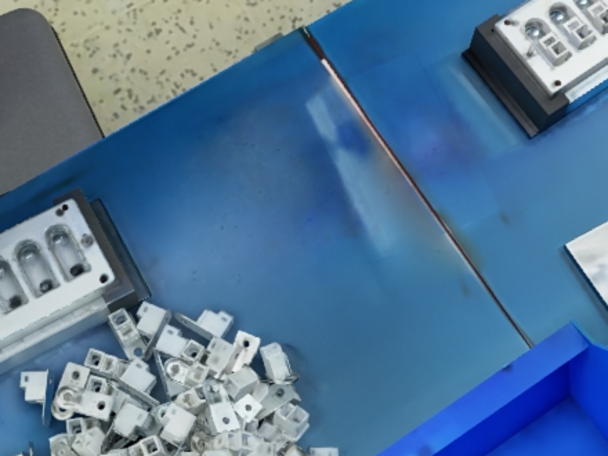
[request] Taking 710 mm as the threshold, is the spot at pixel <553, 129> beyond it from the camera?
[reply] yes
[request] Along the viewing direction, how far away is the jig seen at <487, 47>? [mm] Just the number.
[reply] 1088
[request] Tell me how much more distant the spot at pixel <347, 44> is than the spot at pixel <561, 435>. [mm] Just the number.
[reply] 362
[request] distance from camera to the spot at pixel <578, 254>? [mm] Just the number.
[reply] 1056
